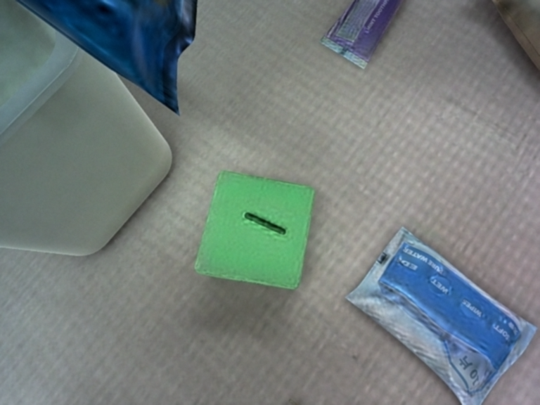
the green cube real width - 7.2 centimetres
